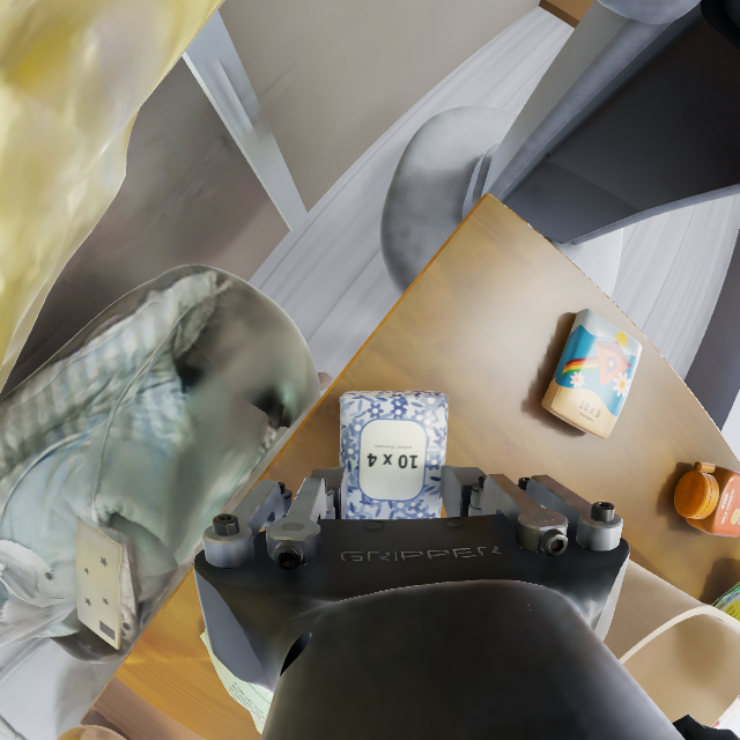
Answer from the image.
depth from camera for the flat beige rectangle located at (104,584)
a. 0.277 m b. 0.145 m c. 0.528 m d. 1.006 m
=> a.
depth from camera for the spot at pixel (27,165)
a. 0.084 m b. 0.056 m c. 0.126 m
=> a.
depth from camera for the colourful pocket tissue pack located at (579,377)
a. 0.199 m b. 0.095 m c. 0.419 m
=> a.
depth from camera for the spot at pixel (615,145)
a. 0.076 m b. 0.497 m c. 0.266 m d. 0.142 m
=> c.
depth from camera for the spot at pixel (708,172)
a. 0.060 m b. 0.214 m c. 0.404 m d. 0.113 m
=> b.
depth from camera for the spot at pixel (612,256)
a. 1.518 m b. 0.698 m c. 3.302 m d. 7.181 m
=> b.
